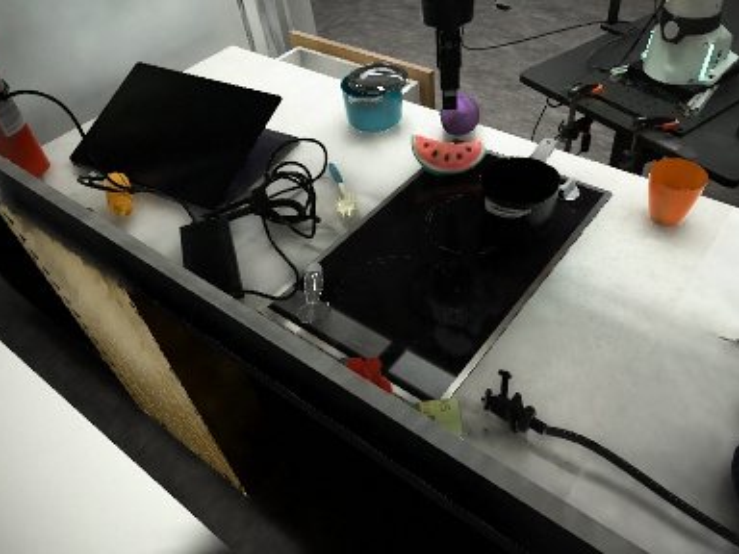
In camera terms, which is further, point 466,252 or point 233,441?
point 233,441

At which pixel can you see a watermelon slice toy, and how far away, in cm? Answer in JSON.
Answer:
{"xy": [451, 152], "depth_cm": 97.4}

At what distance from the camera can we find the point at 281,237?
0.946m

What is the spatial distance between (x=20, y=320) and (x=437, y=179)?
1.780 metres

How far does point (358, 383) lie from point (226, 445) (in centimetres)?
79.9

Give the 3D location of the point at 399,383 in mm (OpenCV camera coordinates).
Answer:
(37, 129, 723)

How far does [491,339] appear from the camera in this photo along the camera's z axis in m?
0.753

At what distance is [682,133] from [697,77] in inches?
5.93

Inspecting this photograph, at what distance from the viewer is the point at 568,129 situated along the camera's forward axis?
1383 millimetres

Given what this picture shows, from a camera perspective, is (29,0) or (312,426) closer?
(312,426)

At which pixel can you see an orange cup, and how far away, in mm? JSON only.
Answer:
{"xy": [668, 206], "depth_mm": 827}

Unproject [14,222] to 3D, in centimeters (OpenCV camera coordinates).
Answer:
(-66.8, -10.4, 117.5)

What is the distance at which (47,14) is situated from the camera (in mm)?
1200

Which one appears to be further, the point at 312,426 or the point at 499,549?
the point at 312,426

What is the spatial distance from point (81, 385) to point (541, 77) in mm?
1623

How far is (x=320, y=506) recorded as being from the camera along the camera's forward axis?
5.064 ft

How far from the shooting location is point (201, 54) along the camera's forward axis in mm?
1495

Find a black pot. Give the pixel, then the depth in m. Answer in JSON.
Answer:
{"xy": [526, 199], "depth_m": 0.930}

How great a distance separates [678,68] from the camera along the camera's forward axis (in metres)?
1.263

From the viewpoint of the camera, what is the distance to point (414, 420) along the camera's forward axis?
579 mm
